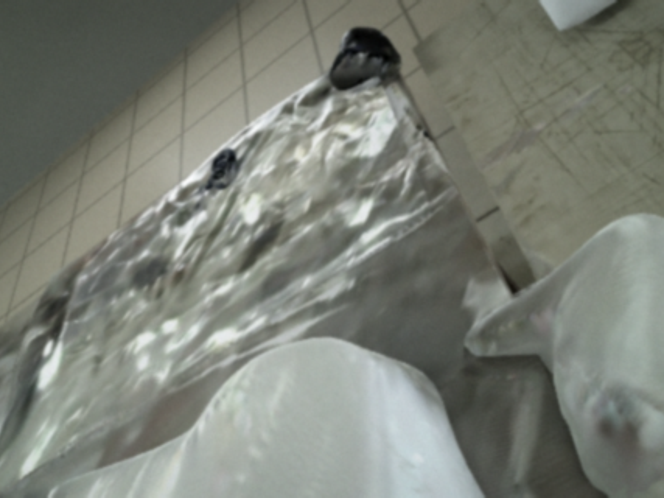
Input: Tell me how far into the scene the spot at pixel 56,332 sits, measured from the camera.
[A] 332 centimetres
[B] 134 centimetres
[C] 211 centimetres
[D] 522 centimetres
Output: B
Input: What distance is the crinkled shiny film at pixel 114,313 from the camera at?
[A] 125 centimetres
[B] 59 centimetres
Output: A
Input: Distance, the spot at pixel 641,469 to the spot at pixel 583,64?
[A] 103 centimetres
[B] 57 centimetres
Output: B
